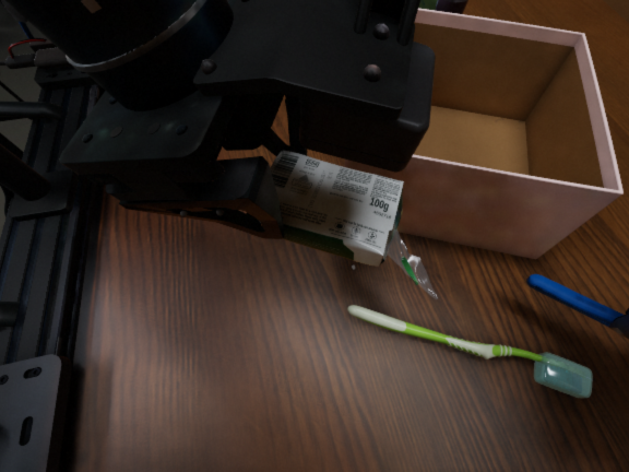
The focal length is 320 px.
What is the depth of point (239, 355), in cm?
25.3
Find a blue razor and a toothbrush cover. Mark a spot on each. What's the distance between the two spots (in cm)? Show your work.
Blue razor: pixel (561, 293), depth ≈ 23.2 cm
Toothbrush cover: pixel (562, 376), depth ≈ 23.5 cm
Offset in the image plane ≈ 6.1 cm
Depth offset = 23.5 - 23.2 = 0.3 cm
Total distance = √(offset in the image plane² + depth offset²) = √(6.1² + 0.3²) = 6.1 cm
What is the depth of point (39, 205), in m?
0.278
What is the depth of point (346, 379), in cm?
24.7
